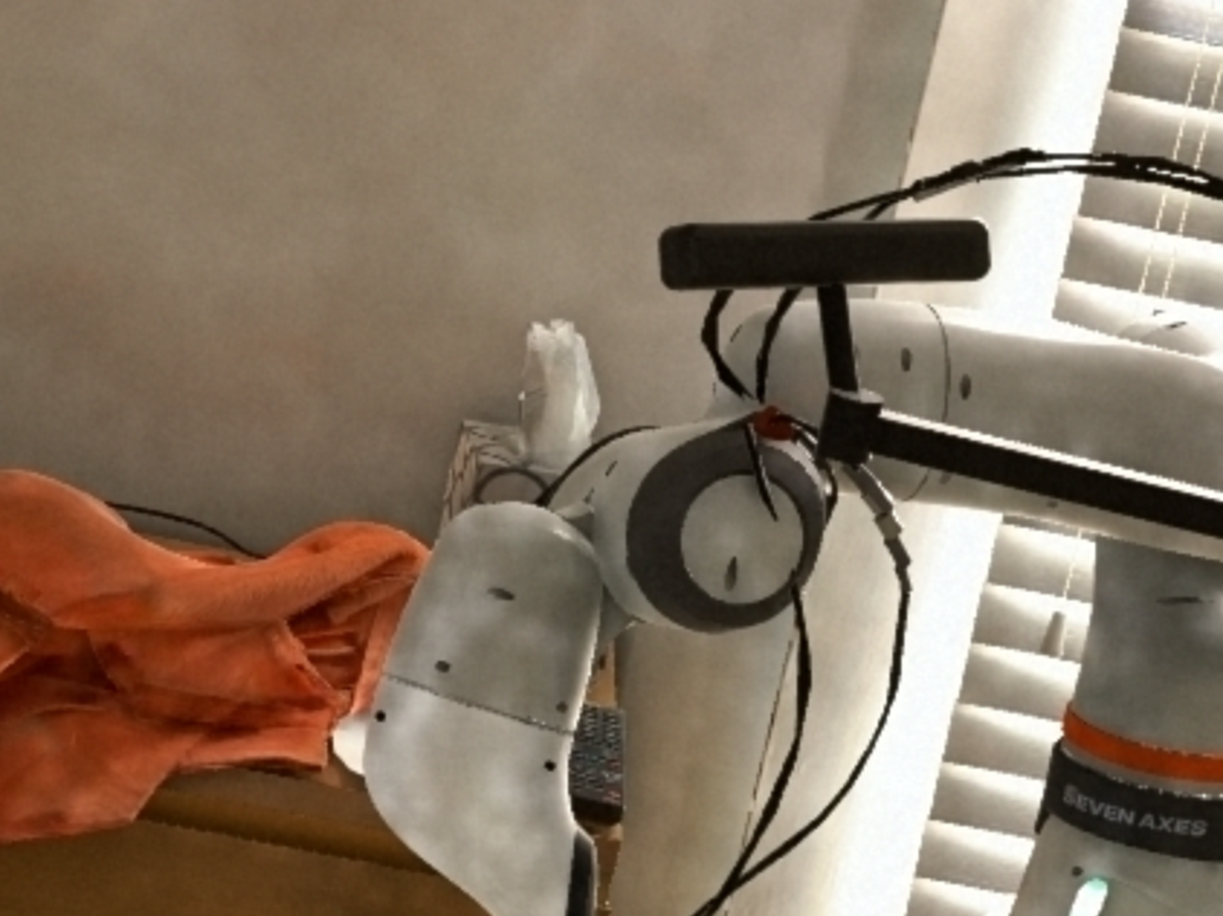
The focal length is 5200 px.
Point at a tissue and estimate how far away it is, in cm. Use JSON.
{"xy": [560, 381], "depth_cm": 347.7}
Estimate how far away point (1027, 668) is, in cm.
357.4
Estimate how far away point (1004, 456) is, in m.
2.39
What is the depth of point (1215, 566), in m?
2.96
